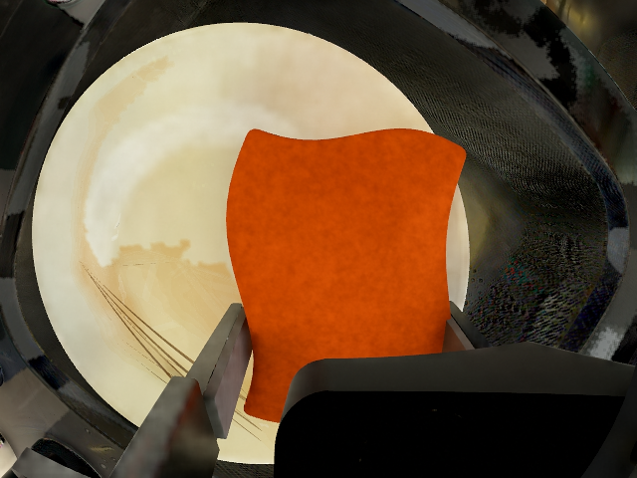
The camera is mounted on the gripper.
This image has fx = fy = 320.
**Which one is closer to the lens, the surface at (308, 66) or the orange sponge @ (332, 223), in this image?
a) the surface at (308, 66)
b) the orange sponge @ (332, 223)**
b)

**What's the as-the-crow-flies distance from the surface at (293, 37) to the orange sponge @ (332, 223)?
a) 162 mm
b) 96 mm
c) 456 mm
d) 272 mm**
b)

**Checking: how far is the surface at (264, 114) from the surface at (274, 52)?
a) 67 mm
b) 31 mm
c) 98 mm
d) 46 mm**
b)

